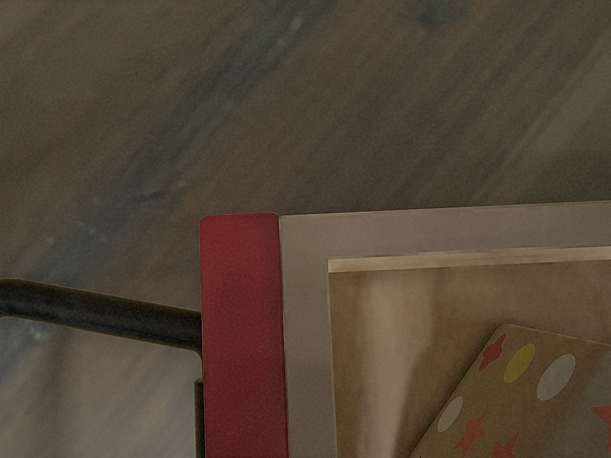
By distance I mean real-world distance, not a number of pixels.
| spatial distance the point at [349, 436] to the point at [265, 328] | 0.094 m. |
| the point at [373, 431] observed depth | 0.147 m. |
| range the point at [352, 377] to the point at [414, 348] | 0.018 m. |
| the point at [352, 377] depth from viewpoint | 0.149 m. |
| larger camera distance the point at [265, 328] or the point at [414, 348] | The point at [414, 348]. |
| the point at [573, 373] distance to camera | 0.099 m. |
